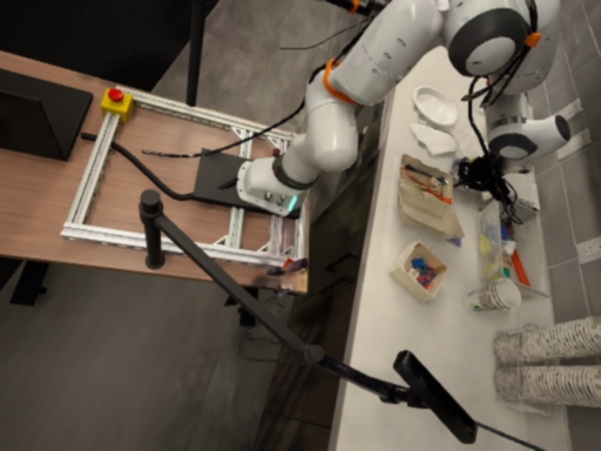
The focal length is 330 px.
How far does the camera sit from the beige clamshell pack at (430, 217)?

1163 mm

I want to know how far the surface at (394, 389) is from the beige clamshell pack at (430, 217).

686 mm

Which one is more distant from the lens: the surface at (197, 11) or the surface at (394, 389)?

the surface at (197, 11)

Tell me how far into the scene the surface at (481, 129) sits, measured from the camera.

1526 mm

